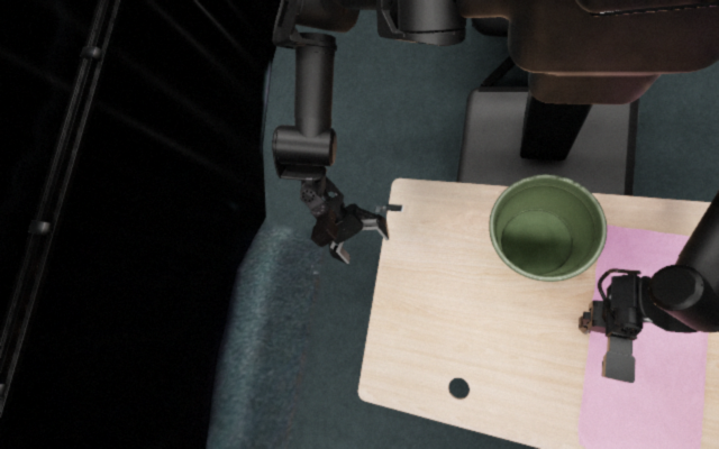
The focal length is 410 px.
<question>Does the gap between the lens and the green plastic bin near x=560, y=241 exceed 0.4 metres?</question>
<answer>Yep</answer>
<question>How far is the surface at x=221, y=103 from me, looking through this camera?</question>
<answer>1.73 metres</answer>
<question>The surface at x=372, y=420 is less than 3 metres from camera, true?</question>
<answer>Yep</answer>
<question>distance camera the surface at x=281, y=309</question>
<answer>1.86 metres</answer>
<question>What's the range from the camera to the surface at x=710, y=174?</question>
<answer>1.47 metres</answer>
